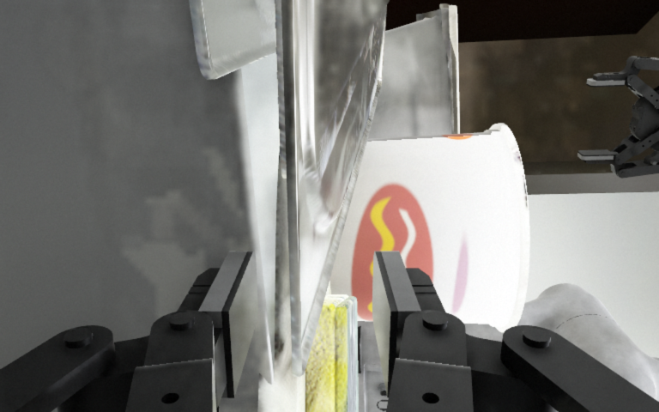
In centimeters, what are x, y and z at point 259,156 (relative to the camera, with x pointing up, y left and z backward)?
(1.7, 2.4, -18.2)

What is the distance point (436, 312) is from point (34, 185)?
135 mm

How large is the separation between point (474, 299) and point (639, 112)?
0.45 metres

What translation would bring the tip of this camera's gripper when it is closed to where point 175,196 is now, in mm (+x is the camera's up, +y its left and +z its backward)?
(27, 45, -25)

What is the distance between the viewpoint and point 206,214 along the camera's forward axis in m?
0.17

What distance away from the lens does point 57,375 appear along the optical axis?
0.09 metres

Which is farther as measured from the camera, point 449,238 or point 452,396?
point 449,238

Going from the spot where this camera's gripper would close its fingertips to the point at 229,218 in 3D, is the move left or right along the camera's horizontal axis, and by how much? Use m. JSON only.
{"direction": "left", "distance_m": 0.028}

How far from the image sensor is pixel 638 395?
8.7 cm

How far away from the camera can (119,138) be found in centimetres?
16.6

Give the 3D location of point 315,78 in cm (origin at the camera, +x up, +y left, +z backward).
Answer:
(3.3, 0.4, -13.9)

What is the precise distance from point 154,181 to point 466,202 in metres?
0.21

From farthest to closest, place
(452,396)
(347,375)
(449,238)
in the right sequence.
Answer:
(449,238), (347,375), (452,396)

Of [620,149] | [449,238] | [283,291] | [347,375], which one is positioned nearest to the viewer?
[283,291]

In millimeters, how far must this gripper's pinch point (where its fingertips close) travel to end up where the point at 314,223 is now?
37

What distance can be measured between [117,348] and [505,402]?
0.08 m

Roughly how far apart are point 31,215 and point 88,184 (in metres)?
0.02

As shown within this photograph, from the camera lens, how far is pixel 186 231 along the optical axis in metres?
0.18

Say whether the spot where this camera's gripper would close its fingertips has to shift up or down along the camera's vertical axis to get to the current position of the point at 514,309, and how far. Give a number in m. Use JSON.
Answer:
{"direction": "down", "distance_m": 0.043}

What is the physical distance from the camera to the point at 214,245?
17.8 centimetres

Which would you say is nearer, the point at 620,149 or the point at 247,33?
the point at 247,33

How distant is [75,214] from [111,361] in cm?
8.8

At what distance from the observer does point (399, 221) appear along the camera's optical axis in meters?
0.34

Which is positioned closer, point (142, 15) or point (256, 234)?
point (142, 15)

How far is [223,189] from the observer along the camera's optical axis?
6.74 inches

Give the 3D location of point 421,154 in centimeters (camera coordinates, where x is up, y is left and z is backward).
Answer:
(3.5, -6.1, -35.6)

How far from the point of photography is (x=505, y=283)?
33.5 centimetres
